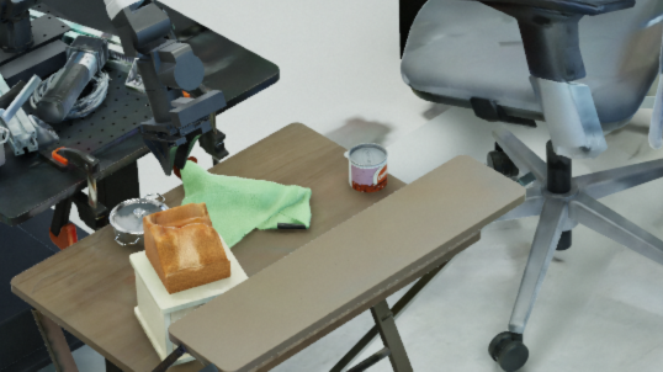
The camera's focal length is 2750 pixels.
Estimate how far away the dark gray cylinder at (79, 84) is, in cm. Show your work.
Actual span ≈ 8.9 cm
Opposite edges: (59, 69), (102, 101)
Apparent span = sqrt((102 - 59)^2 + (101 - 69)^2) = 54 px
Depth = focal length * actual span / apparent span = 2750 * 8.9 / 54 = 453.2 cm
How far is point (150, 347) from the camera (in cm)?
421.3
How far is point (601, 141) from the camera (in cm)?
499.7
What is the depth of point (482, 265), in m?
5.50
